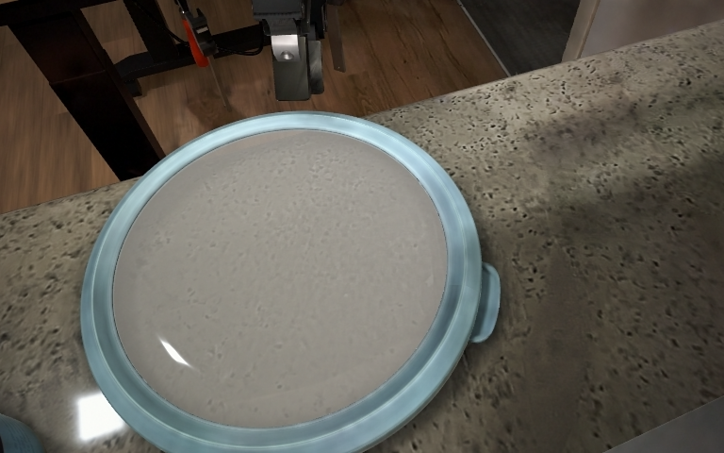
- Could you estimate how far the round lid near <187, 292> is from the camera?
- about 0.272 m
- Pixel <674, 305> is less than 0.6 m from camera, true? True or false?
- true
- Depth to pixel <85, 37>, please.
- about 0.679 m
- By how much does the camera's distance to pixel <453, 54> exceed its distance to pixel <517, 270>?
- about 1.386 m
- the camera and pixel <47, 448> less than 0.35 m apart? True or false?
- true
